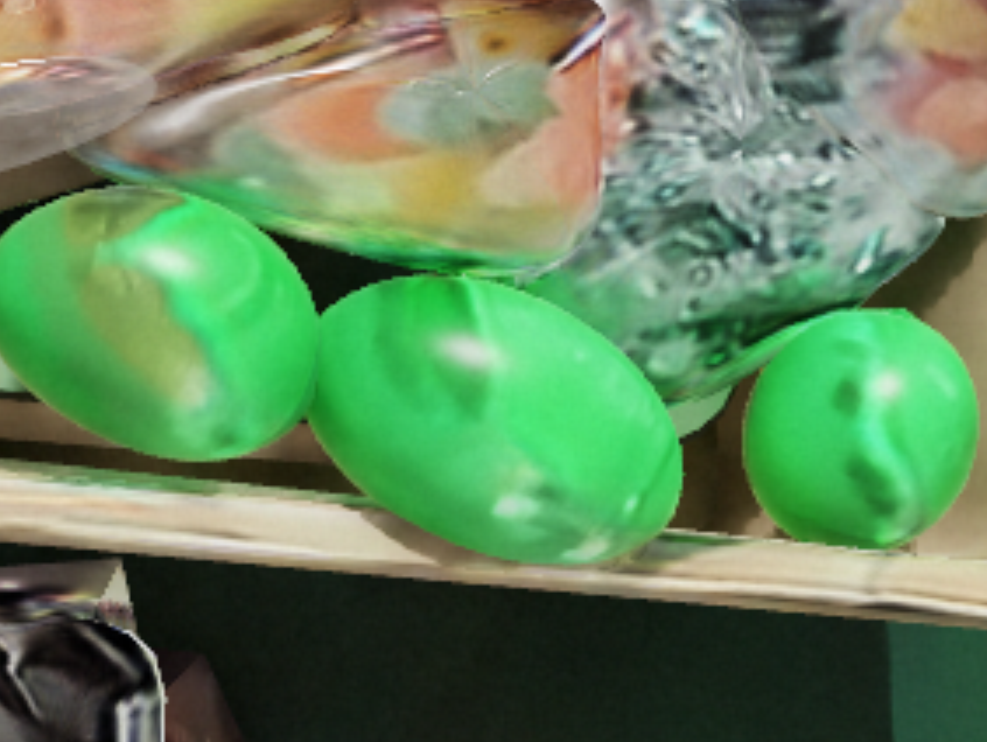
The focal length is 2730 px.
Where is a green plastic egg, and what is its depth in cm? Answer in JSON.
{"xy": [183, 316], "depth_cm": 42.7}
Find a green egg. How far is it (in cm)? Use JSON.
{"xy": [855, 467], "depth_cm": 46.7}
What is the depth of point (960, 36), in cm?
48.8
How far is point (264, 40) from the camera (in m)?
0.444
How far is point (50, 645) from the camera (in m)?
0.451
